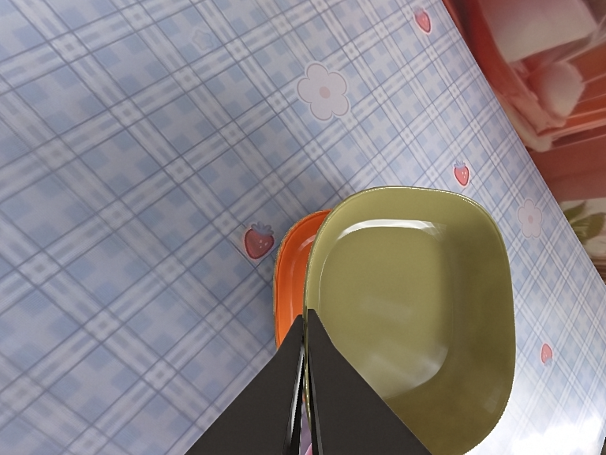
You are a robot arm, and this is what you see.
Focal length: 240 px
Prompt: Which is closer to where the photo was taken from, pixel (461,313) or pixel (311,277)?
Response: pixel (311,277)

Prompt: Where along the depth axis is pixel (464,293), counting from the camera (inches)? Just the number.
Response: 6.7

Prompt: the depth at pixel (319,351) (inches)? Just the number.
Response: 2.8

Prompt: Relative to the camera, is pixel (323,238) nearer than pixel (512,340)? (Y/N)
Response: Y.

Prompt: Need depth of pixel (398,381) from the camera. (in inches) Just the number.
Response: 5.9

